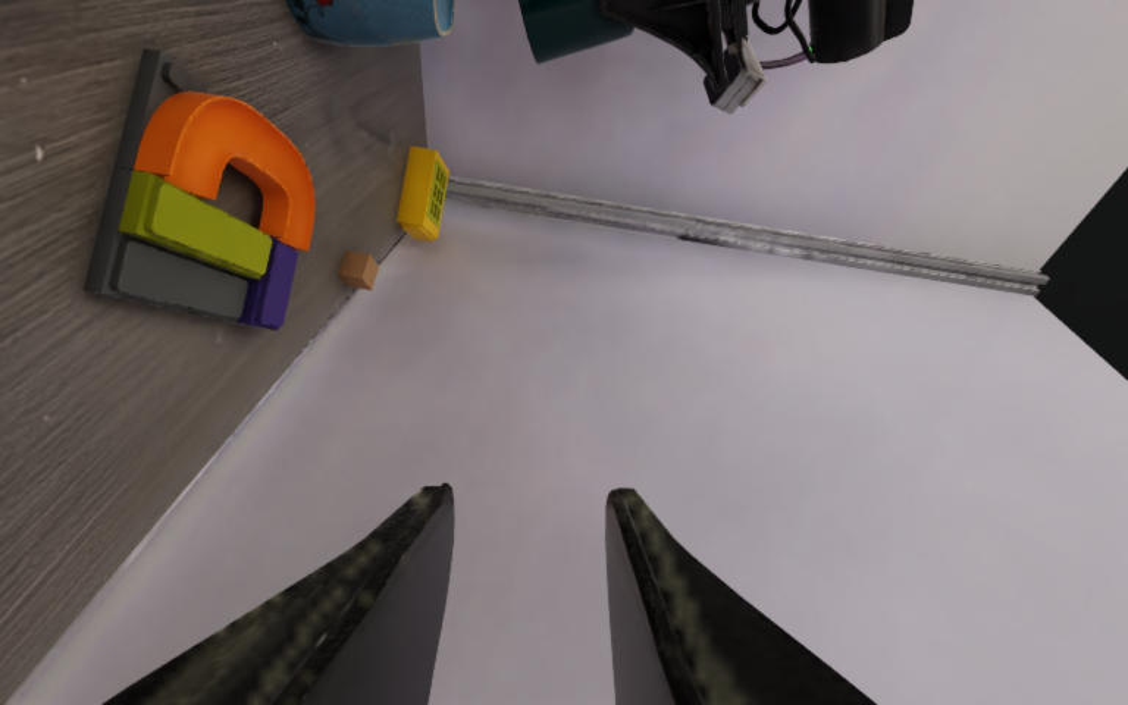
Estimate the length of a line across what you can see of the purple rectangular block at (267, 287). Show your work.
True size ≈ 6.3 cm
Endpoints: (259, 327), (278, 239)
Size in pixels = √((278 - 259)² + (327 - 239)²) = 90 px
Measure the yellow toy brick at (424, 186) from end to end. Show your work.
True size ≈ 11.3 cm
Endpoints: (415, 239), (431, 149)
Size in pixels = √((431 - 415)² + (239 - 149)²) = 91 px
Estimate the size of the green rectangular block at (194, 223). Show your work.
True size ≈ 8.9 cm
Endpoints: (126, 199), (269, 251)
Size in pixels = √((269 - 126)² + (251 - 199)²) = 152 px
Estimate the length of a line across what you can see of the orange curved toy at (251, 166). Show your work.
True size ≈ 11.9 cm
Endpoints: (151, 117), (313, 197)
Size in pixels = √((313 - 151)² + (197 - 117)²) = 181 px
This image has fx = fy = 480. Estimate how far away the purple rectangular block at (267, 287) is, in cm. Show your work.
Depth = focal length · true size / size in pixels = 480 · 6.3 / 90 = 33.6 cm
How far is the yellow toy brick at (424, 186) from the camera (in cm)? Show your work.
Depth = focal length · true size / size in pixels = 480 · 11.3 / 91 = 59.6 cm
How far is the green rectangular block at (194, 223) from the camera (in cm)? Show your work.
Depth = focal length · true size / size in pixels = 480 · 8.9 / 152 = 28.1 cm
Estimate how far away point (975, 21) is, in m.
0.56
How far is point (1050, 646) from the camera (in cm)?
34.0
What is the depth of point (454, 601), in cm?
32.1
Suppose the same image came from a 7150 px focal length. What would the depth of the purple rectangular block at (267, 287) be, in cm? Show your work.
Depth = focal length · true size / size in pixels = 7150 · 6.3 / 90 = 500.5 cm
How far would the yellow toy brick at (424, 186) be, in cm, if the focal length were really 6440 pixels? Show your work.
Depth = focal length · true size / size in pixels = 6440 · 11.3 / 91 = 799.7 cm
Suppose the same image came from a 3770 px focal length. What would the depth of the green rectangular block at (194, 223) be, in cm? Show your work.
Depth = focal length · true size / size in pixels = 3770 · 8.9 / 152 = 220.7 cm
